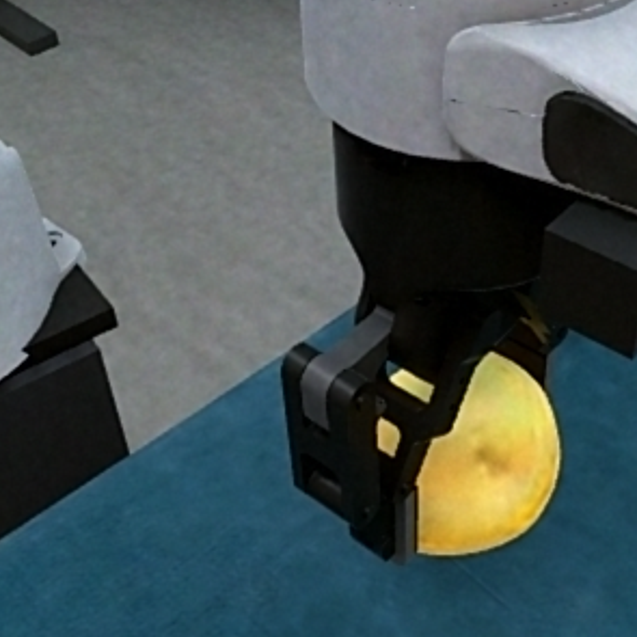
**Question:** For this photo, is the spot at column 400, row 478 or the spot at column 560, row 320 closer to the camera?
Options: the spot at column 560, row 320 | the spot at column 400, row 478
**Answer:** the spot at column 560, row 320

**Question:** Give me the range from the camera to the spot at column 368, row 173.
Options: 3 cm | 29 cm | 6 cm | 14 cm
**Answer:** 29 cm

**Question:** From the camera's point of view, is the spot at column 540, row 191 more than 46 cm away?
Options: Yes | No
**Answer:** No

